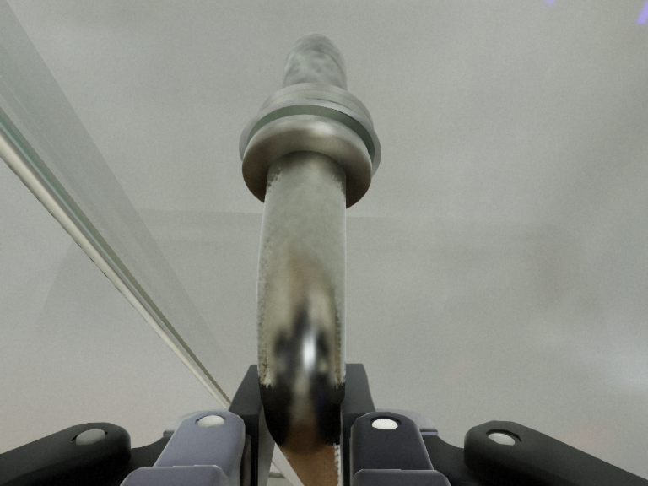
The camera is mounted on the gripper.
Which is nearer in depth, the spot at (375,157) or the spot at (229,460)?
the spot at (229,460)

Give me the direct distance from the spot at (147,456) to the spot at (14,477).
~0.8 inches

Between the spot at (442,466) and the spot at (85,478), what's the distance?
~2.2 inches

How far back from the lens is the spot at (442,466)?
~2.9 inches

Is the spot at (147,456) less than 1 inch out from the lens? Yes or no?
no

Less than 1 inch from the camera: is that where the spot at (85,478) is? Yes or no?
no

